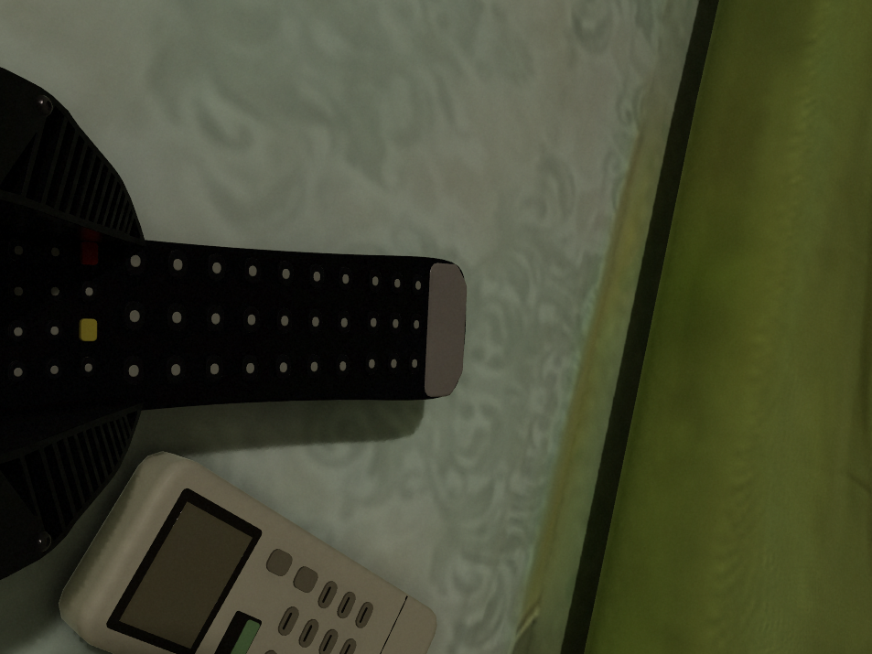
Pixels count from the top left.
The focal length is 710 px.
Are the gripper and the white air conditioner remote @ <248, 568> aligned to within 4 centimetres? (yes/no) No
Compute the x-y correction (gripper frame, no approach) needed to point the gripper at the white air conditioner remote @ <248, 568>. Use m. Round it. 0.02 metres right and 0.08 metres down
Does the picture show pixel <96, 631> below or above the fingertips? Below
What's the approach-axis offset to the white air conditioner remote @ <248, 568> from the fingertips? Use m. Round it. About 0.04 metres
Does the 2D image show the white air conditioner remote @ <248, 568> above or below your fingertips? Below
